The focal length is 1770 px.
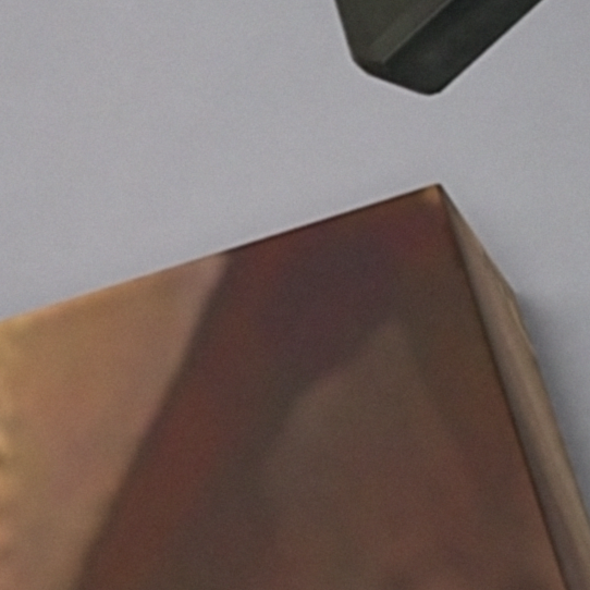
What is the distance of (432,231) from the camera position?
0.27 metres

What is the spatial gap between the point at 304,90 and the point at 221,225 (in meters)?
0.03

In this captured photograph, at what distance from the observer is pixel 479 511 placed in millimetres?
248

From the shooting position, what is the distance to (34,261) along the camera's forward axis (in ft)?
1.16

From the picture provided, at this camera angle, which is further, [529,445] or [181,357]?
[181,357]

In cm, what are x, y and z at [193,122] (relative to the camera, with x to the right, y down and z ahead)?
(-2.0, -3.4, 35.1)

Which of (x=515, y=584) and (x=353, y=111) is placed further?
(x=353, y=111)

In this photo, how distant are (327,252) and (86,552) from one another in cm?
6.0

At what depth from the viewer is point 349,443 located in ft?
0.85

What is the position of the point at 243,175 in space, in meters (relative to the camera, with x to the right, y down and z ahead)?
(-0.010, -0.023, 0.341)

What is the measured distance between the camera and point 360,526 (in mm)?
254

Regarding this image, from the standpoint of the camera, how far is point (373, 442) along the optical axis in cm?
25.9

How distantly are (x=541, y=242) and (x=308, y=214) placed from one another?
4.6 centimetres

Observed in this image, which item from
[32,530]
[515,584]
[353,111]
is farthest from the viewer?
[353,111]

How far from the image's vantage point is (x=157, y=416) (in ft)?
0.90

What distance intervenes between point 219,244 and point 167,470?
7.6 cm

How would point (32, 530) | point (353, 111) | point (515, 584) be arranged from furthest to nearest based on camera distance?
point (353, 111) → point (32, 530) → point (515, 584)

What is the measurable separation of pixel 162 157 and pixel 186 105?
12 mm

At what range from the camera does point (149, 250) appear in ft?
1.12

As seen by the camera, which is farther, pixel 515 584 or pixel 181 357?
pixel 181 357

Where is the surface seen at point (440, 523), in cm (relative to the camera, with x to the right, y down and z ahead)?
(2.0, 3.2, 24.9)

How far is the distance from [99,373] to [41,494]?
0.85 inches

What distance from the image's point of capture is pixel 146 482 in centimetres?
27.1
